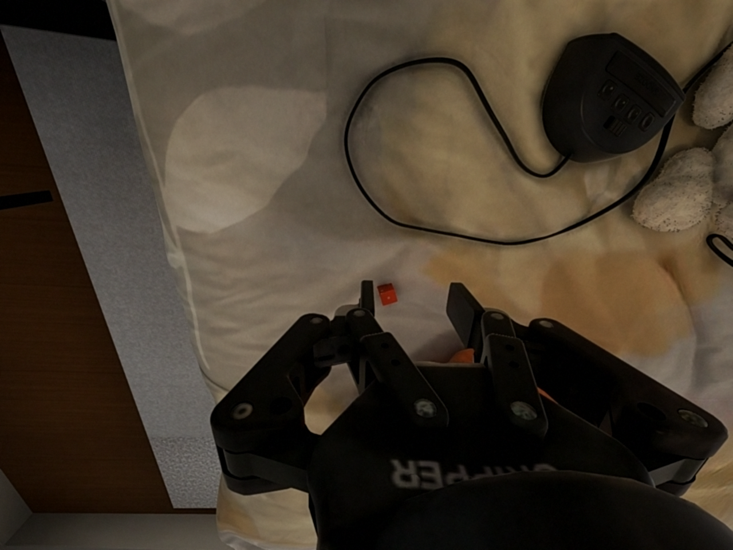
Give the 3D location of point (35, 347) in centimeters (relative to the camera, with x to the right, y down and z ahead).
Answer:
(-132.6, 29.0, 110.4)

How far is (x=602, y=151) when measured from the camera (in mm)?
223

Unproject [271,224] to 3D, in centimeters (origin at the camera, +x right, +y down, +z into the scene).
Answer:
(-8.8, -4.7, 25.4)

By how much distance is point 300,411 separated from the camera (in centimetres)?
7.5

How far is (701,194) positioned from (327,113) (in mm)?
304

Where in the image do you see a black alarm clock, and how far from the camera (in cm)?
[613,92], 20.1 cm

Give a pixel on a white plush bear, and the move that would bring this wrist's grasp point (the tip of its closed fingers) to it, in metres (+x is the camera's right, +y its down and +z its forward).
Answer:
[673, 203], offset (0.222, -0.070, 0.052)

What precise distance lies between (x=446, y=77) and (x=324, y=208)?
14.5 centimetres

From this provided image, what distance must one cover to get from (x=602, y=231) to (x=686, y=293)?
0.138 meters

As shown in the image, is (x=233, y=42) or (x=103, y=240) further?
(x=103, y=240)

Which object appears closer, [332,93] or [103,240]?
[332,93]

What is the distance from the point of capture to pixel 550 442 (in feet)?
0.230

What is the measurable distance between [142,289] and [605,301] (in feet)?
4.252

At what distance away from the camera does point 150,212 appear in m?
0.902

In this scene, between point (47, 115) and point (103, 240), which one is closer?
point (47, 115)

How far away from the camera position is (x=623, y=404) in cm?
7.9

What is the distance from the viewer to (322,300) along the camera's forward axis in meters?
0.294

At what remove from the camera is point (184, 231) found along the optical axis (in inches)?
10.36

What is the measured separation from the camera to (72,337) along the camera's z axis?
1092 millimetres
